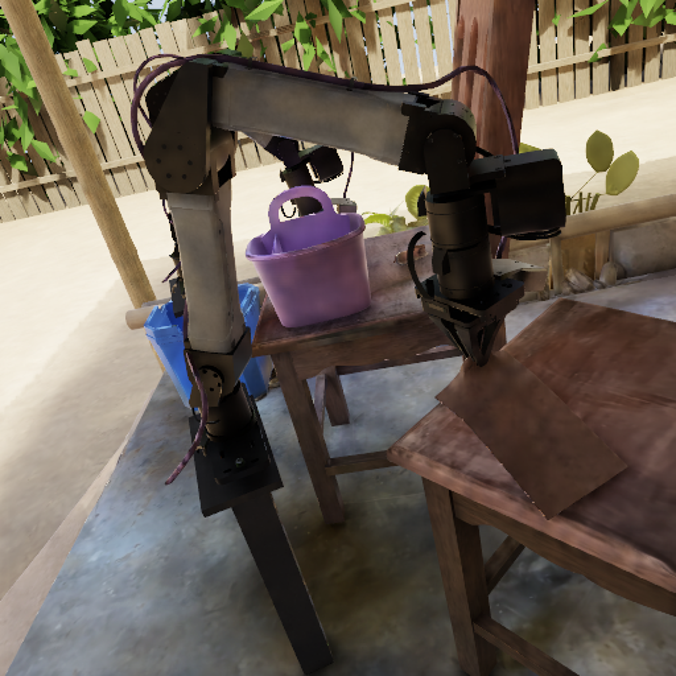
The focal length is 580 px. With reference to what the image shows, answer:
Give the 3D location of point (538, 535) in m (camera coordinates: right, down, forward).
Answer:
(0.225, 0.222, 0.658)

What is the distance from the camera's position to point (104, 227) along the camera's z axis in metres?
1.961

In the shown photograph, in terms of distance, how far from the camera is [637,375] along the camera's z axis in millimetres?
752

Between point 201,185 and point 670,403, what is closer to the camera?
point 201,185

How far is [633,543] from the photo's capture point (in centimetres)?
54.9

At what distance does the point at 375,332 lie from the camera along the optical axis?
102.6 cm

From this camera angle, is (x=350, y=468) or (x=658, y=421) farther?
(x=350, y=468)

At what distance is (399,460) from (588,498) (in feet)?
0.727

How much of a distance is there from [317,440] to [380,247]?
452mm

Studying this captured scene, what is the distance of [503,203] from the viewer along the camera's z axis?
538 millimetres

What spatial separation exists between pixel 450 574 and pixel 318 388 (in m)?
0.698

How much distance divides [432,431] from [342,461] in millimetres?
509

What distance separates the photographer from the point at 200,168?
556 millimetres

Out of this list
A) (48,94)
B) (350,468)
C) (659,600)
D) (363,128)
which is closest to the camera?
(363,128)

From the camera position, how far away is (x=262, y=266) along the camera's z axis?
100.2 centimetres

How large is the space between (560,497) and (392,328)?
0.484 meters

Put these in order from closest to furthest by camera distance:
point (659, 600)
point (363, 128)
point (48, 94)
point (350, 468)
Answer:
point (363, 128)
point (659, 600)
point (350, 468)
point (48, 94)

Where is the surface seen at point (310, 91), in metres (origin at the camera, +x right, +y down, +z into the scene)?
(-0.024, -0.219, 0.520)

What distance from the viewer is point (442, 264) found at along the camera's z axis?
578 millimetres

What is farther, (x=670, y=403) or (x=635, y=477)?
(x=670, y=403)

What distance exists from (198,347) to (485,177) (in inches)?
14.78

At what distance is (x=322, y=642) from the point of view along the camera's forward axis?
1004mm

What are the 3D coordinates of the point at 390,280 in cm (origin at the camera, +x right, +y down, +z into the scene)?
(10.3, -11.4, 116.0)
